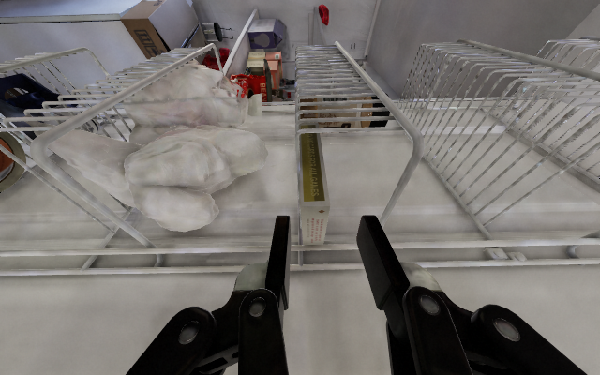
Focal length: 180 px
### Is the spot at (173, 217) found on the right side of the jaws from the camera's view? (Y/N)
N

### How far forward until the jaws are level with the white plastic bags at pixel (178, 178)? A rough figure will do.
Roughly 7 cm.

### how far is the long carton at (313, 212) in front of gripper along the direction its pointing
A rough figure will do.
It's 1 cm.

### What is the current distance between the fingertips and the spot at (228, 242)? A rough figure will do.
About 12 cm.

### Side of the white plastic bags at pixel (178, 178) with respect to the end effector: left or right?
I'd say left.

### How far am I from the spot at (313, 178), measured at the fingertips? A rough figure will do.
The gap is 3 cm.

